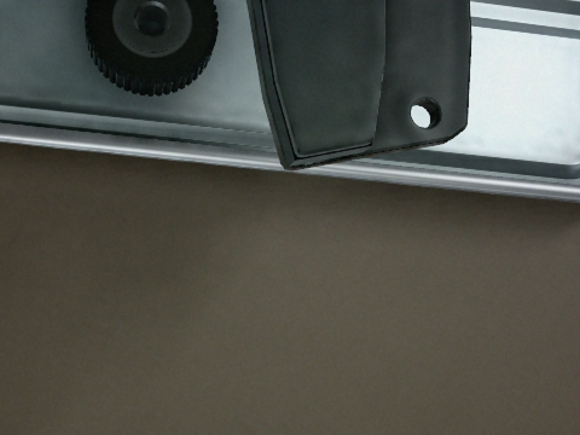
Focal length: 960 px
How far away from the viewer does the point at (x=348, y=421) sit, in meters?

About 0.230 meters

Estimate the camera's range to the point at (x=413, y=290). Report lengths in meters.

About 0.239 meters

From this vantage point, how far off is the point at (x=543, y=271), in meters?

About 0.245 meters

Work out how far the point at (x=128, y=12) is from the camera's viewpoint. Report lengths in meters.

About 0.218 meters

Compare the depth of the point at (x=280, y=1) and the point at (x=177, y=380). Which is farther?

The point at (x=177, y=380)

